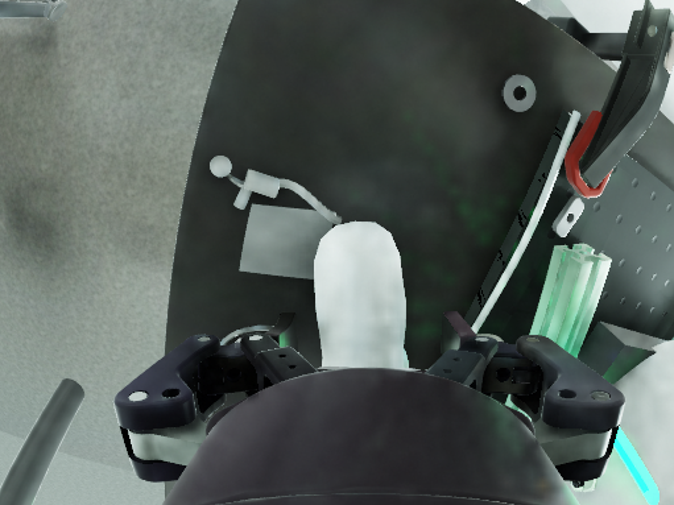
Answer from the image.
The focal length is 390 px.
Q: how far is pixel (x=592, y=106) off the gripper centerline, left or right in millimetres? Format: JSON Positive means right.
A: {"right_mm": 128}
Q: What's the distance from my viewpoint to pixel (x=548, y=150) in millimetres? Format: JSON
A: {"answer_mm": 190}
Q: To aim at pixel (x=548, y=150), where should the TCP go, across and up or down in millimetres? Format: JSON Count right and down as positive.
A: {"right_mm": 97, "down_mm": -94}
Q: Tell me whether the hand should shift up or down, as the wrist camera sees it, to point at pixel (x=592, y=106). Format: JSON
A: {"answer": "up"}
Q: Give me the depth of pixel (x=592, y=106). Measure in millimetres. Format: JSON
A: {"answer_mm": 186}
